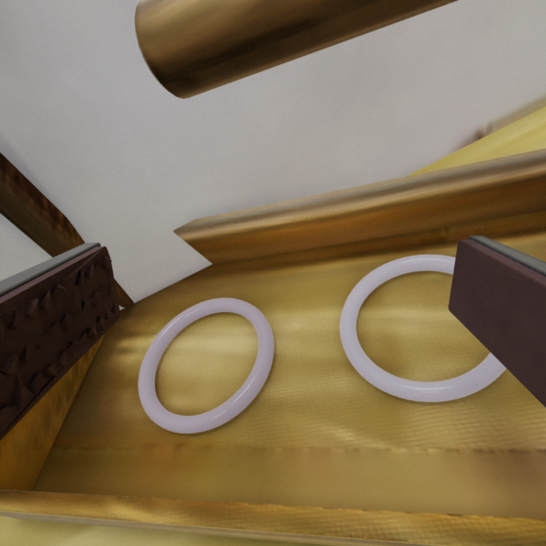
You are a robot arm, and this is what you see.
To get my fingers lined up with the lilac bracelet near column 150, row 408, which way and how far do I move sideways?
Left by 6.3 cm
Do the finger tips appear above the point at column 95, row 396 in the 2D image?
Yes
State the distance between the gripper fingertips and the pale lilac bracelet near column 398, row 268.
9.8 cm
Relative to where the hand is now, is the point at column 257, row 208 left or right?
Left
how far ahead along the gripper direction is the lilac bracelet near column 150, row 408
5.1 cm
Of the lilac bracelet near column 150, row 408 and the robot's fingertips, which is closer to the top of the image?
The robot's fingertips
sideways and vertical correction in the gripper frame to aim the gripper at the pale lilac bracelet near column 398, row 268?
Right by 5.3 cm, down by 2.3 cm
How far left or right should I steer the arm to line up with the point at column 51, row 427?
Left by 11.9 cm
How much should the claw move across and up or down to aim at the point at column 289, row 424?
Right by 0.1 cm, down by 7.6 cm
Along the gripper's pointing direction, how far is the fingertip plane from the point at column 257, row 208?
11.3 cm
